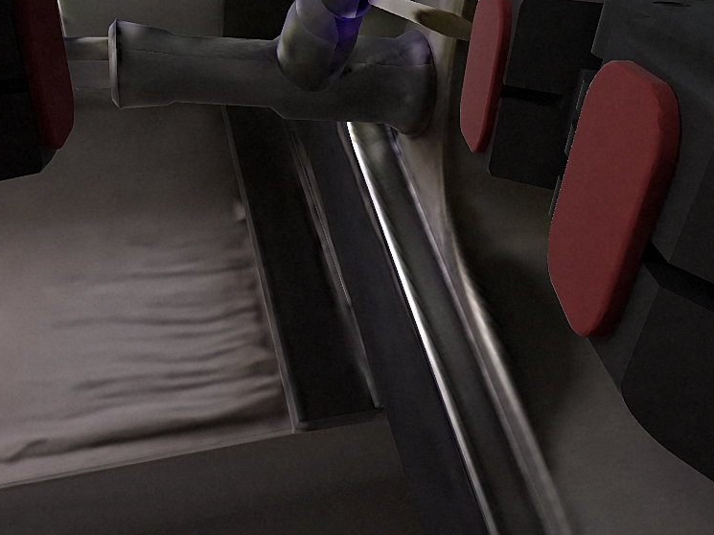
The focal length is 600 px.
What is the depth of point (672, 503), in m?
0.20
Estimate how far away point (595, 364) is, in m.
0.23
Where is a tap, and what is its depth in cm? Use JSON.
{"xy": [307, 81], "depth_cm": 23.1}
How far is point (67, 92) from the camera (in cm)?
14.9
